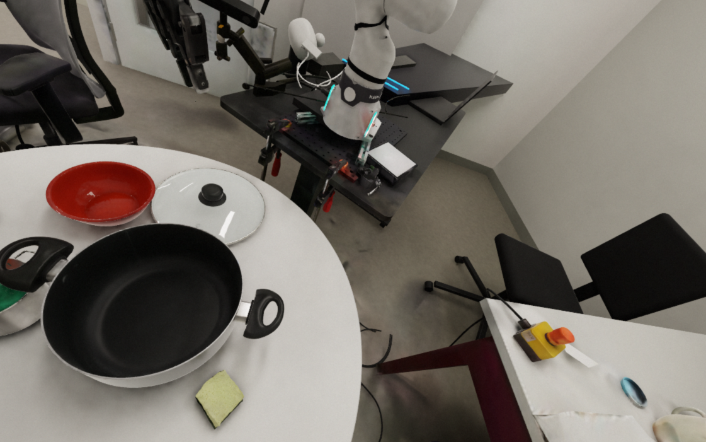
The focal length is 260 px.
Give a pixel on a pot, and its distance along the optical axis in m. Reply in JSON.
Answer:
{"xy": [188, 297], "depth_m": 0.464}

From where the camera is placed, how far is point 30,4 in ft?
3.10

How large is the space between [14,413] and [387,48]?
896 millimetres

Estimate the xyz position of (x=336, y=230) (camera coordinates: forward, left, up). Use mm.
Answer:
(1746, 124, -72)

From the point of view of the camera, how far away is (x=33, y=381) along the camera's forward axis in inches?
12.65

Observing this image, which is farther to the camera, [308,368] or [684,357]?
[684,357]

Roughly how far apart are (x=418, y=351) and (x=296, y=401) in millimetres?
1151

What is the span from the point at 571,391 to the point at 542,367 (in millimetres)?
84

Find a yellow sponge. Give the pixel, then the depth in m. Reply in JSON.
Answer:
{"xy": [218, 389], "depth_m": 0.381}

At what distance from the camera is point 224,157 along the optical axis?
69.54 inches

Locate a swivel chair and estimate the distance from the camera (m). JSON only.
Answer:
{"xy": [684, 273], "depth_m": 1.138}

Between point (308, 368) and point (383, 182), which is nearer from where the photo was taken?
point (308, 368)

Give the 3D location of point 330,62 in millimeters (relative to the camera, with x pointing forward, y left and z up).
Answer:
(1103, 101, 647)

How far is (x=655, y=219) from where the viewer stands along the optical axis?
1.32 meters

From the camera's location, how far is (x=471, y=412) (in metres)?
1.32

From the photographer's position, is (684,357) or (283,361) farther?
(684,357)

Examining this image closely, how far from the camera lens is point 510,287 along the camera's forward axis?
52.23 inches

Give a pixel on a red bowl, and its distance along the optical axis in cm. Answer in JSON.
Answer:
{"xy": [96, 193], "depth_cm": 51.6}

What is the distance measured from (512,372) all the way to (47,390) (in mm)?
896

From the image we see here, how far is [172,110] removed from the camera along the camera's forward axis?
186.9cm

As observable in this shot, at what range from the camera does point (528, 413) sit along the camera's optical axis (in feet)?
2.00
